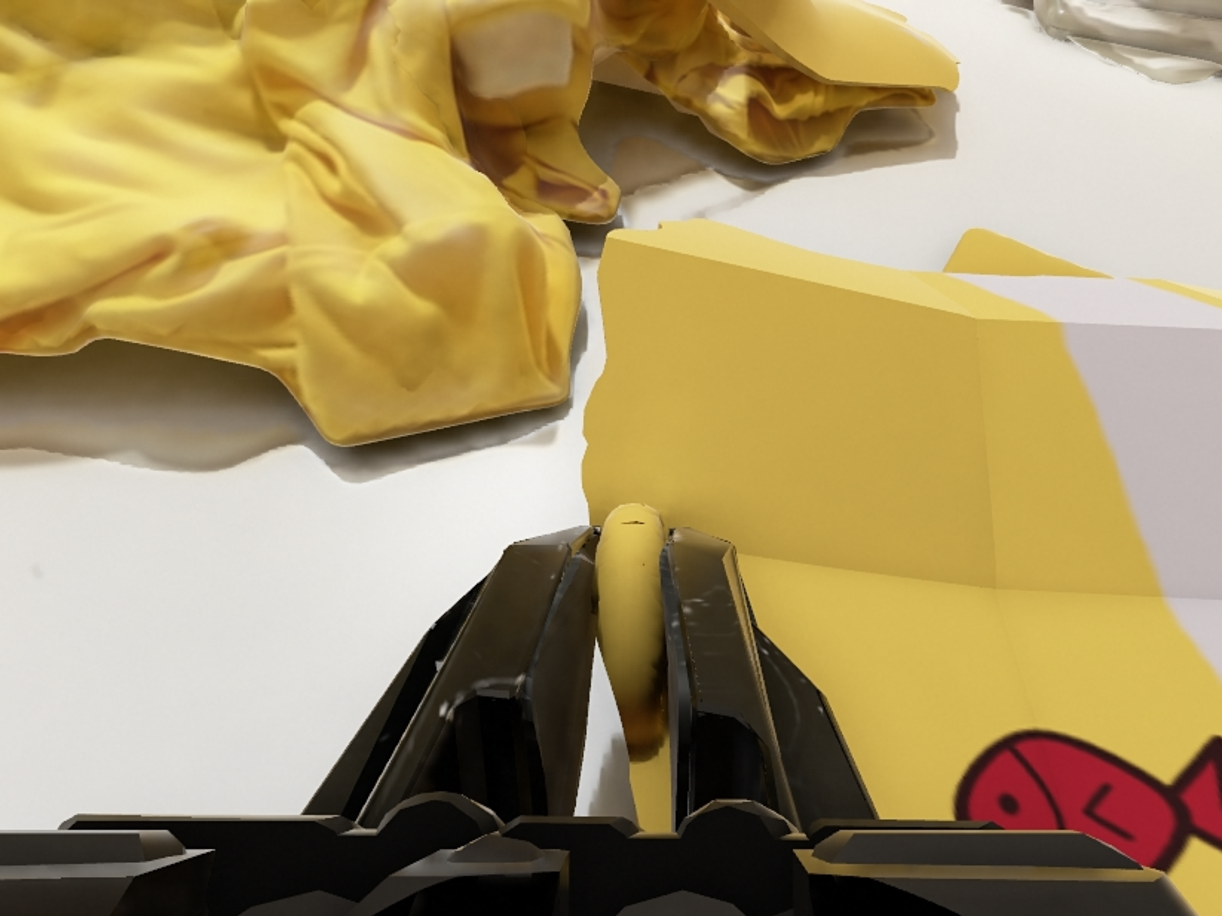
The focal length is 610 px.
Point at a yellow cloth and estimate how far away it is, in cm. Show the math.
Location: (772, 92)
Opposite edges: (604, 82), (958, 82)
Size in pixels = 958 - 604 = 354 px
Physical size ≈ 14.9 cm
Depth = focal length * physical size / size in pixels = 610 * 14.9 / 354 = 25.7 cm
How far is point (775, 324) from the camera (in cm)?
11.6
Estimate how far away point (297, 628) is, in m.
0.119
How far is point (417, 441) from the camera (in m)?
0.149
